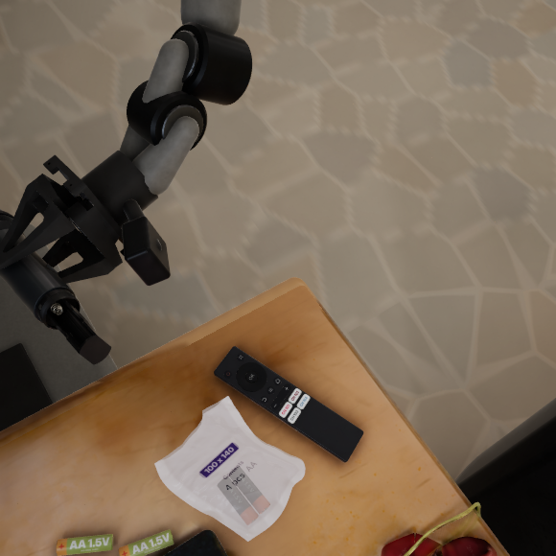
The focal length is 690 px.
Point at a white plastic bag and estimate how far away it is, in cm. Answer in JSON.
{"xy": [206, 467], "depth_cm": 69.0}
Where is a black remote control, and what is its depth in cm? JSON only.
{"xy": [266, 386], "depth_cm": 74.8}
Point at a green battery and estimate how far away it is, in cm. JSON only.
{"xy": [63, 544], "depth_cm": 63.5}
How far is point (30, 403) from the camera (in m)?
1.289
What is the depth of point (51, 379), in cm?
132.5
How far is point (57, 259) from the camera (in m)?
0.638
